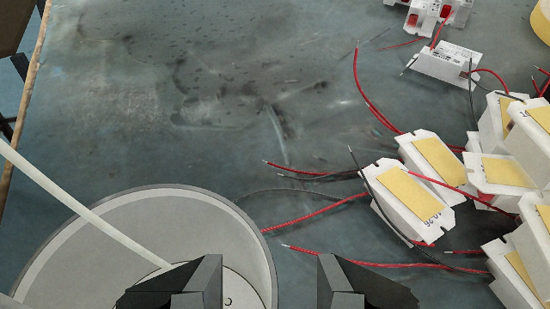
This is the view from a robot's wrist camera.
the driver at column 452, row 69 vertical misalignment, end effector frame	15.1 centimeters up.
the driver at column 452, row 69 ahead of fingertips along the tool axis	32.5 centimeters.
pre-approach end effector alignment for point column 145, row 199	6.0 centimeters left; 2.8 centimeters up.
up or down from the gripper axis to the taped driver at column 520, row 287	Down.
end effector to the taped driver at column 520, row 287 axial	14.2 centimeters.
